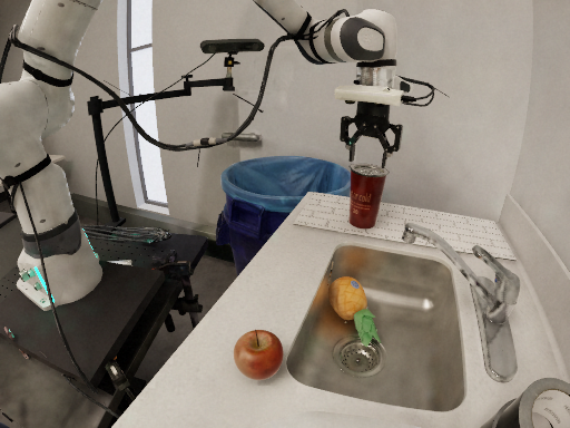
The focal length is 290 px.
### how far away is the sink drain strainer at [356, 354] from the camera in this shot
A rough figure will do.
Seen from the camera, the sink drain strainer at [356, 354] lies at a depth of 57 centimeters.

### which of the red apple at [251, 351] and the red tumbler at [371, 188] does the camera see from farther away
Seen from the camera, of the red apple at [251, 351] and the red tumbler at [371, 188] the further one is the red tumbler.

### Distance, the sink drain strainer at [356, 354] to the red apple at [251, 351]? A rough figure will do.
The vector from the sink drain strainer at [356, 354] to the red apple at [251, 351] has a length of 35 centimeters.

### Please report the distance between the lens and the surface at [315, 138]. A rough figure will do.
From the viewpoint of this photo, the surface at [315, 138] is 146 centimeters away.

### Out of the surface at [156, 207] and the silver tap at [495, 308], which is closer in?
The nearer to the camera, of the surface at [156, 207] and the silver tap at [495, 308], is the silver tap at [495, 308].

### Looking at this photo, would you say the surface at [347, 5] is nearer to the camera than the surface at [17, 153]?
no

